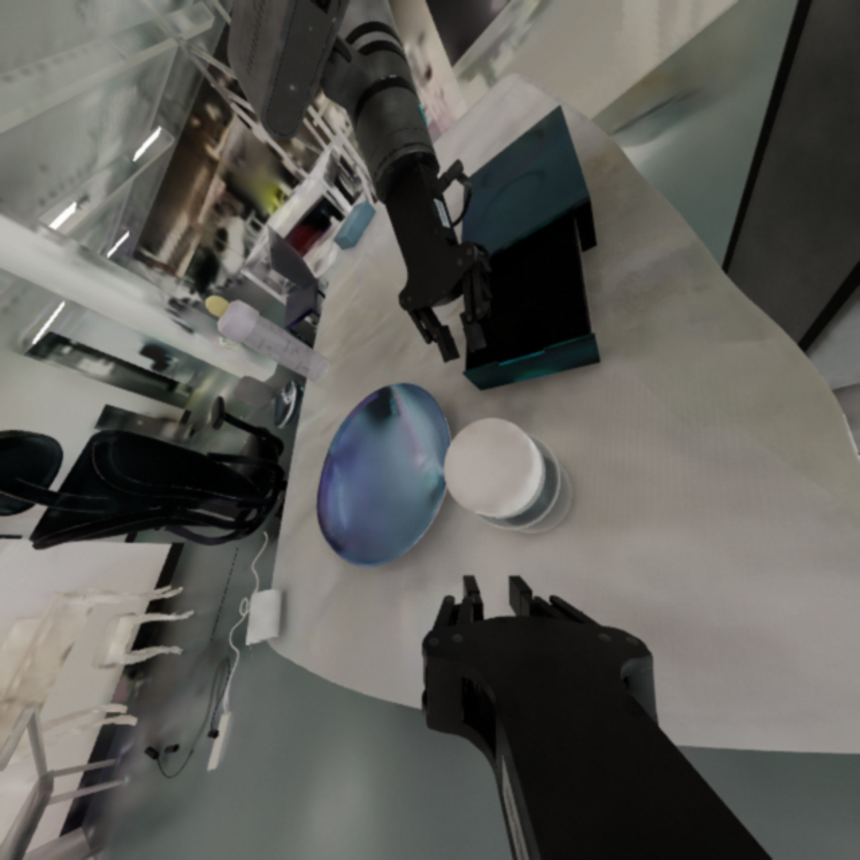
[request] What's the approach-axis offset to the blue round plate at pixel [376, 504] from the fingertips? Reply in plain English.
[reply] Roughly 20.1 cm.
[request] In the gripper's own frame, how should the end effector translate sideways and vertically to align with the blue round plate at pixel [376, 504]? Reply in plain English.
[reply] The sideways and vertical offset from the gripper's axis to the blue round plate at pixel [376, 504] is 11.2 cm left and 2.0 cm up.
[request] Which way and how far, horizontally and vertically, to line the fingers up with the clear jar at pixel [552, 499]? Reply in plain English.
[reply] 4.8 cm right and 5.6 cm up to line up with the clear jar at pixel [552, 499].
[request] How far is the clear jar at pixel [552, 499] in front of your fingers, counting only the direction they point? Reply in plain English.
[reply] 1.4 cm along the approach axis.
